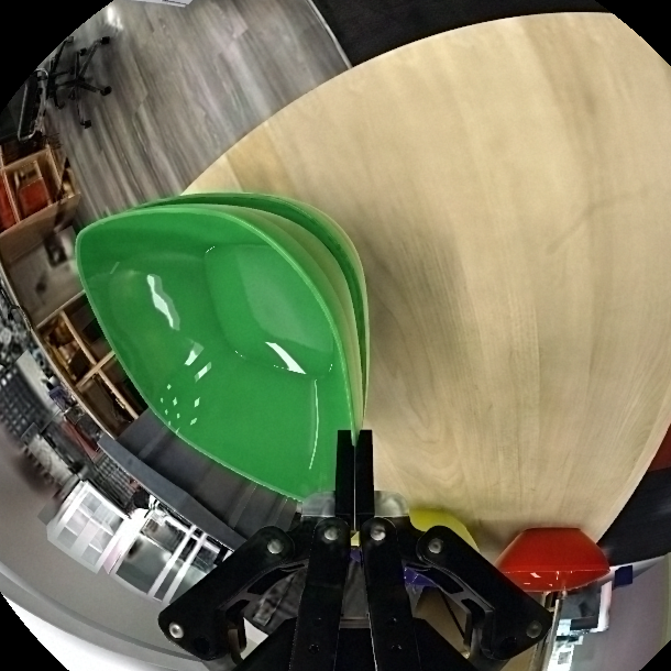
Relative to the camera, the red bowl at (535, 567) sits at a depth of 232mm.
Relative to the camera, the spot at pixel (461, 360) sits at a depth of 206mm.
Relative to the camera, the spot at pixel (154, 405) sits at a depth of 220mm.
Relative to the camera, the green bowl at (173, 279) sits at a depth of 195mm.
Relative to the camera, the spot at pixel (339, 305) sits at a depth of 82mm.
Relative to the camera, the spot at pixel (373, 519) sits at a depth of 81mm.
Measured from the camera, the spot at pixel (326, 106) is 140mm away.
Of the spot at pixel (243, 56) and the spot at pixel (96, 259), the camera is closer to the spot at pixel (96, 259).
